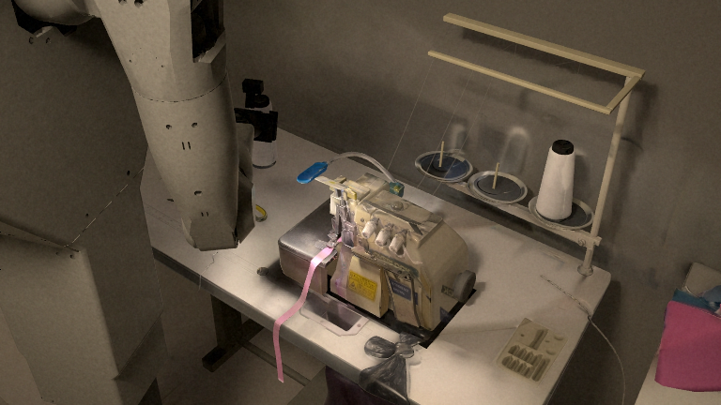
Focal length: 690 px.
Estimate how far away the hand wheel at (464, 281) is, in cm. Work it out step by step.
Actual size ≈ 5.9 cm
Edges: (457, 297), (470, 271)
Size in pixels = √((470 − 457)² + (297 − 271)²) = 29 px
Distance from the camera = focal length × actual size ÷ size in pixels = 690 × 5.9 ÷ 29 = 140.4 cm
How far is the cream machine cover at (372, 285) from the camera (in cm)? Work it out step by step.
Actual size ≈ 18.6 cm
Edges: (336, 266), (415, 307)
Size in pixels = √((415 − 336)² + (307 − 266)²) = 89 px
Distance from the camera = focal length × actual size ÷ size in pixels = 690 × 18.6 ÷ 89 = 144.2 cm
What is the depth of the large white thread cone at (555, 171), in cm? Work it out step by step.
Actual size ≈ 18.4 cm
Edges: (552, 222), (558, 139)
Size in pixels = √((558 − 552)² + (222 − 139)²) = 83 px
Distance from the camera = focal length × actual size ÷ size in pixels = 690 × 18.4 ÷ 83 = 153.0 cm
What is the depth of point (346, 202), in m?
1.359
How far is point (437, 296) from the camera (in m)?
1.333
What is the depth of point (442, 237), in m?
1.337
